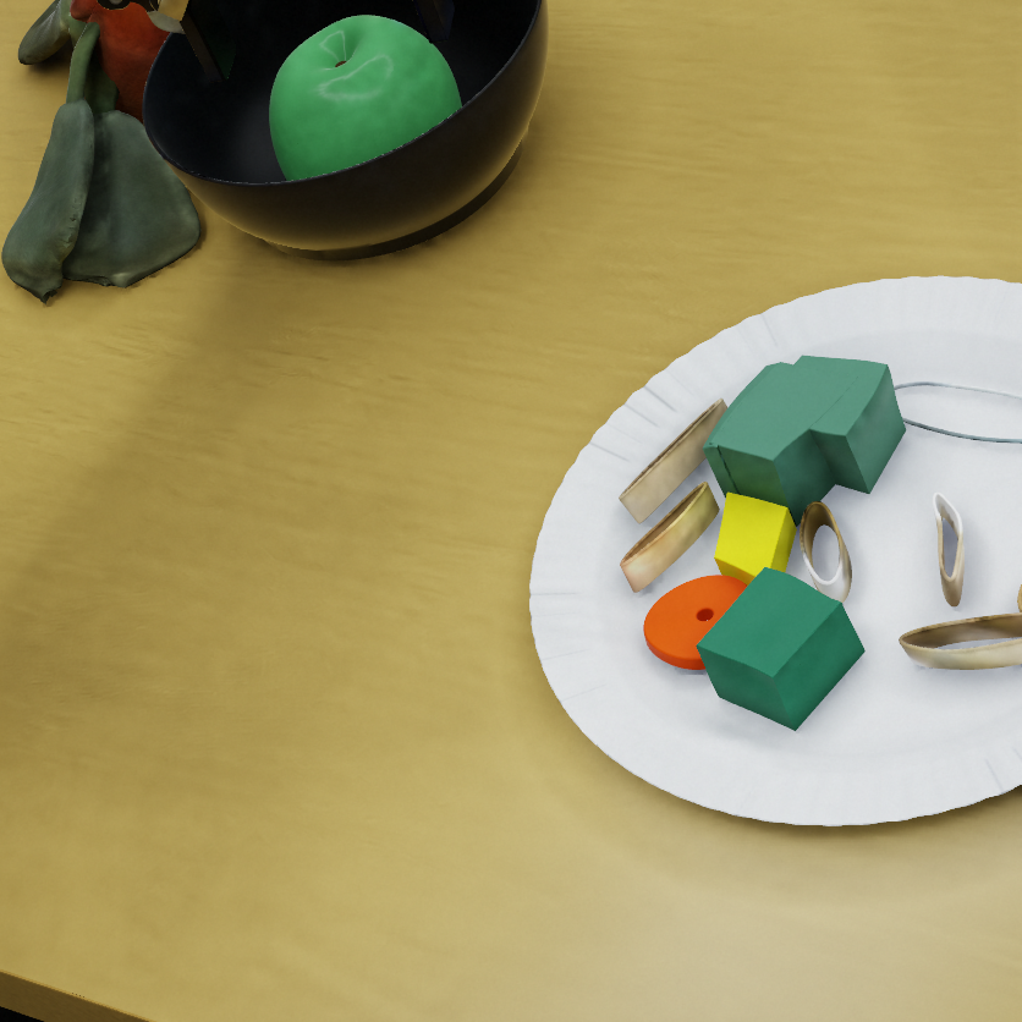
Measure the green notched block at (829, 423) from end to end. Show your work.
True size ≈ 6.3 cm
Endpoints: (715, 475), (895, 394)
Size in pixels = sqrt((895 - 715)^2 + (475 - 394)^2) = 197 px
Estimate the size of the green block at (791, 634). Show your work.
True size ≈ 4.7 cm
Endpoints: (732, 704), (826, 595)
Size in pixels = sqrt((826 - 732)^2 + (704 - 595)^2) = 144 px
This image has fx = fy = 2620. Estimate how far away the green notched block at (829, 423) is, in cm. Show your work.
Depth = focal length * true size / size in pixels = 2620 * 6.3 / 197 = 83.8 cm
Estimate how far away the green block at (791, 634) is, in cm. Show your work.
Depth = focal length * true size / size in pixels = 2620 * 4.7 / 144 = 85.5 cm
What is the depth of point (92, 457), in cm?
103.3
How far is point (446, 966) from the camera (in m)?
0.803
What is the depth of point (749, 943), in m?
0.767
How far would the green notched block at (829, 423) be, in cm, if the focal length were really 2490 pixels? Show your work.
Depth = focal length * true size / size in pixels = 2490 * 6.3 / 197 = 79.6 cm
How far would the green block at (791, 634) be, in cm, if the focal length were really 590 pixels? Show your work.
Depth = focal length * true size / size in pixels = 590 * 4.7 / 144 = 19.3 cm
